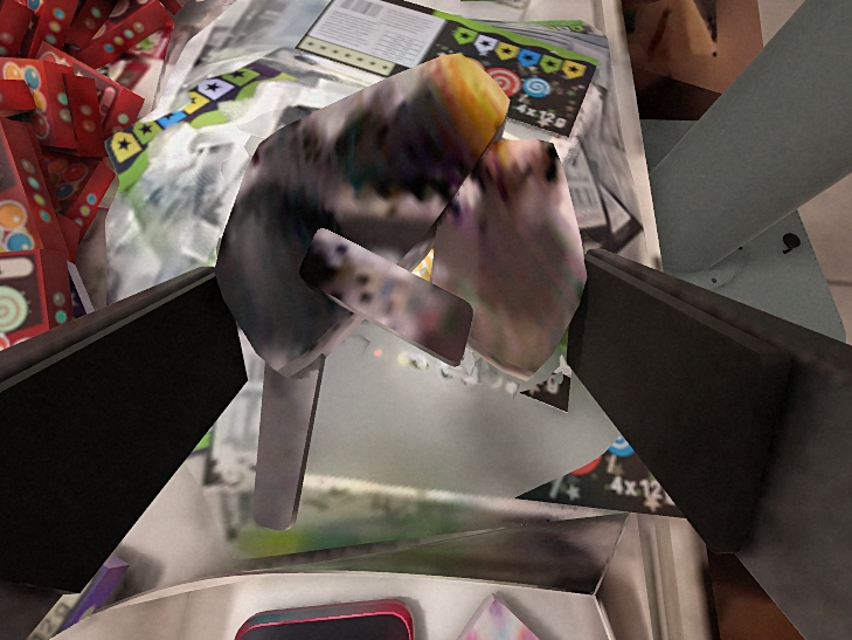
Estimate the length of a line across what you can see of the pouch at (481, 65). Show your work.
Physical size ≈ 18.9 cm
Endpoints: (321, 13), (584, 99)
Apparent size = √((584 − 321)² + (99 − 13)²) = 277 px
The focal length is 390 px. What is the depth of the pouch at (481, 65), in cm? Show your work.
Depth = focal length × physical size / apparent size = 390 × 18.9 / 277 = 26.6 cm
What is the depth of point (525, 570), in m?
0.158
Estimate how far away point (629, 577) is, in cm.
17.3
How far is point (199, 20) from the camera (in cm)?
32.2
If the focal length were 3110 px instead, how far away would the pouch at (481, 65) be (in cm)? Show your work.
Depth = focal length × physical size / apparent size = 3110 × 18.9 / 277 = 212.2 cm
